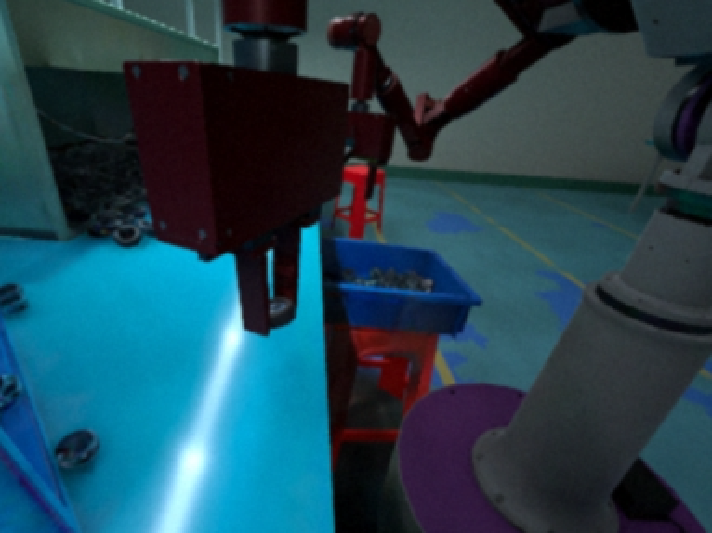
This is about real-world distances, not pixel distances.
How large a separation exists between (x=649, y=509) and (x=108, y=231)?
104.8cm

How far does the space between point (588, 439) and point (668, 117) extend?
0.45m

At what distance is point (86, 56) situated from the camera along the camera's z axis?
0.46m

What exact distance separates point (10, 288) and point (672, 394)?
81.0 centimetres

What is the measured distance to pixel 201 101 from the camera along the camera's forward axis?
0.460 feet

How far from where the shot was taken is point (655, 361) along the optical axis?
0.51 meters

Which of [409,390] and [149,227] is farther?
[409,390]

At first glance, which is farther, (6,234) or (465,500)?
(465,500)

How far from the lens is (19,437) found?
0.17m

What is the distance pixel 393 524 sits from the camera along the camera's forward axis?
700 millimetres

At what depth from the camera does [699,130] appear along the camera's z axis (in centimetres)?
46.5

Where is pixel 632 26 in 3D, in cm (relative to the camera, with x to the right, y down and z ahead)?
(35.1, -31.1, 55.1)

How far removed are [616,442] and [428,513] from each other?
319 millimetres

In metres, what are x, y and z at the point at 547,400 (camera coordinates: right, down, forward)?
(0.298, 0.226, 0.610)

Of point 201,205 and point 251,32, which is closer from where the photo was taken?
point 201,205

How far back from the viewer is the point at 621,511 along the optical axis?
705 millimetres

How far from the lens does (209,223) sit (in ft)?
0.53
